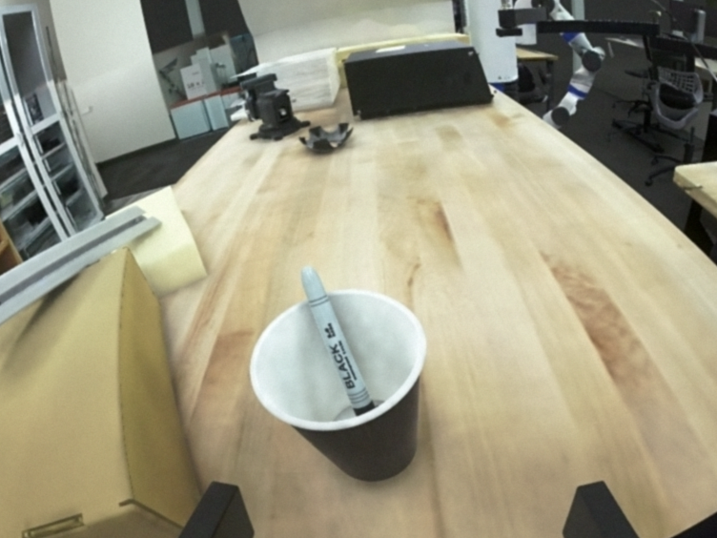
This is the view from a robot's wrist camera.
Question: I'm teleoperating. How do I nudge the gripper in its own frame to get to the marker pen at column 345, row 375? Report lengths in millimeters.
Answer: 34 mm to the left; 22 mm down; 109 mm forward

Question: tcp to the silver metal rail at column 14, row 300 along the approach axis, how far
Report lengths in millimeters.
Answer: 121 mm

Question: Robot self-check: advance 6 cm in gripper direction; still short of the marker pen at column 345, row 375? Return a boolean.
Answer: true

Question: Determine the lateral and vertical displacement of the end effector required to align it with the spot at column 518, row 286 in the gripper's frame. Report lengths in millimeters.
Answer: 107 mm to the right; 14 mm down

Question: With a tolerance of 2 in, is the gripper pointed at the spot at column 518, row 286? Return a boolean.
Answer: false

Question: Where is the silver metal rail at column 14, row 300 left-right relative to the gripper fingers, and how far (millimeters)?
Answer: 355 mm to the left

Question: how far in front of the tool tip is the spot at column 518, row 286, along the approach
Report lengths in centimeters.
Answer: 26.2 cm

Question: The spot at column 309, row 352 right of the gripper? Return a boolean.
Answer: false

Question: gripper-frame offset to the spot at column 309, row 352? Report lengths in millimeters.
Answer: 59 mm to the left; 18 mm down; 128 mm forward

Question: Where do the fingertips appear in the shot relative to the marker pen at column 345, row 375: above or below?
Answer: below

